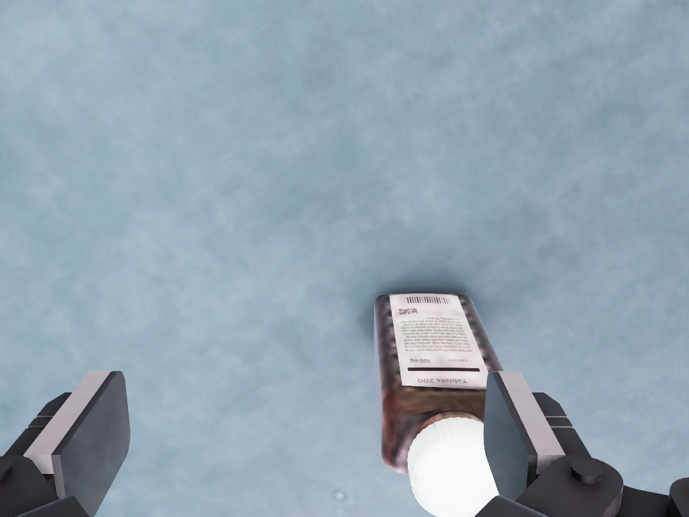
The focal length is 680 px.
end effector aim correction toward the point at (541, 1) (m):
right 0.114, up 0.105
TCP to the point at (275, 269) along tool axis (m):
0.244
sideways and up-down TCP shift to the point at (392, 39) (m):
right 0.035, up 0.085
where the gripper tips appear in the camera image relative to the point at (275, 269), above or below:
below
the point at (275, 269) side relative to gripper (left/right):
left
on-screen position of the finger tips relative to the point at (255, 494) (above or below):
above
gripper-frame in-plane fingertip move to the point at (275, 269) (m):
left 0.033, down 0.048
